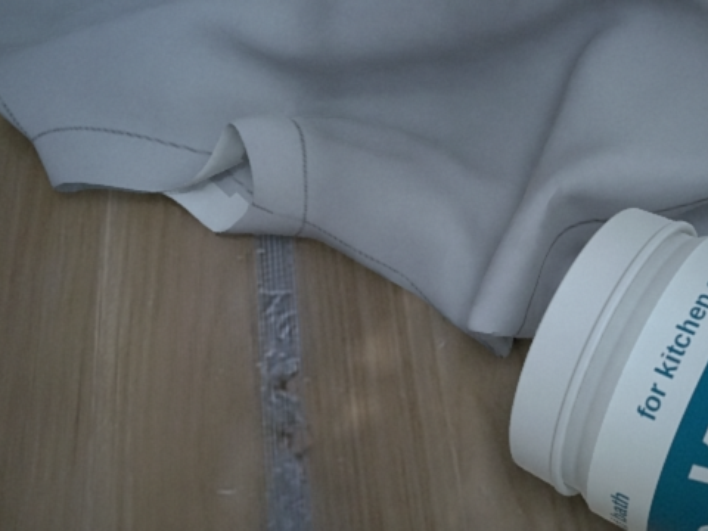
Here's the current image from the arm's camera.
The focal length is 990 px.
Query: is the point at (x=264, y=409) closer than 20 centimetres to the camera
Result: no
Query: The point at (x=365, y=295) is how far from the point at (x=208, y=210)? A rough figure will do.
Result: 11 centimetres
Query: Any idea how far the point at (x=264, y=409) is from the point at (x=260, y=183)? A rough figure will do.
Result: 11 centimetres
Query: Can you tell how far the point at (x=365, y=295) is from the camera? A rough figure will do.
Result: 47 centimetres
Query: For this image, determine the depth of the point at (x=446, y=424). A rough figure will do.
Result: 43 centimetres
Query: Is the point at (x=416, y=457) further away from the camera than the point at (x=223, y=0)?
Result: no
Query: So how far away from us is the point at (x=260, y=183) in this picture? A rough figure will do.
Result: 48 centimetres
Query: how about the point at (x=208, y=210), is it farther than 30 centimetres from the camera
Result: yes
